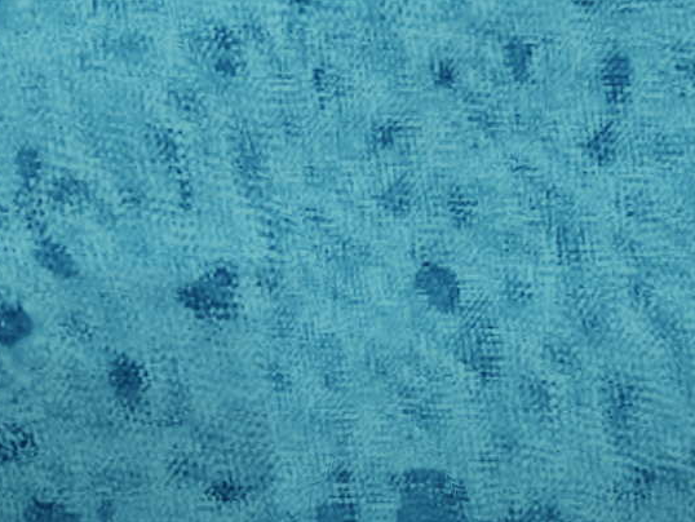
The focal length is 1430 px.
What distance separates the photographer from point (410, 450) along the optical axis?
79mm

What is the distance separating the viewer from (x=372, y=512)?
0.079 m

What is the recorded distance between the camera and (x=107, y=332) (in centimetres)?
7.7

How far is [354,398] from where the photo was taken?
0.256 feet

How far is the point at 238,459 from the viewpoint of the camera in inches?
3.09

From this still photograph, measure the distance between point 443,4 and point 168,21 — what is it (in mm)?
14

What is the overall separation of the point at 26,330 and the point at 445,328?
2.3cm

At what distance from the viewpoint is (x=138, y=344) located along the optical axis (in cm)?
7.7

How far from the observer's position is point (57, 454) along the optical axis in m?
0.078

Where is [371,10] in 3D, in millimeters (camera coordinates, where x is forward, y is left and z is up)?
(75, -1, 13)

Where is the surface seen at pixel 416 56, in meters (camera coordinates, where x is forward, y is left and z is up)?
(0.076, -0.004, 0.011)

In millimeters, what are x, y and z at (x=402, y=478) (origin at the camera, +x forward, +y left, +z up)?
(79, -3, -12)

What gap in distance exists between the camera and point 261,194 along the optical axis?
0.251 feet

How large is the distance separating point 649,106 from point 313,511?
0.028 m

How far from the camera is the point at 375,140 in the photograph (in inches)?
3.00

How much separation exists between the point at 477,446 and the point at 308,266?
14mm
